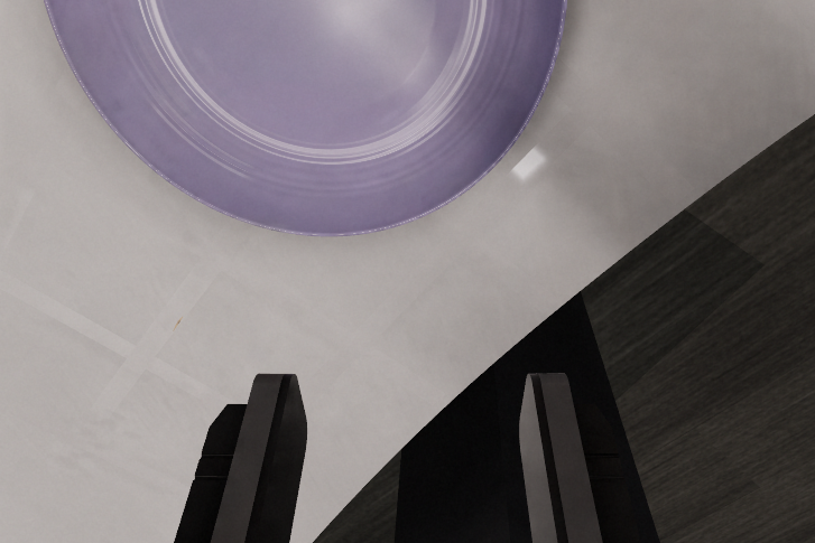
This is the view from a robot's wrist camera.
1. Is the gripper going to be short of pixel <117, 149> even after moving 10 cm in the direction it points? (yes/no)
yes
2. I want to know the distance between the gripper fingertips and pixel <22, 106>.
27.5 cm
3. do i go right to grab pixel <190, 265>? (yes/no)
no
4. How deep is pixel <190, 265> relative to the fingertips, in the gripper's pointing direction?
18.3 cm
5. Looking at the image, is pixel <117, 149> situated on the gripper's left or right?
left
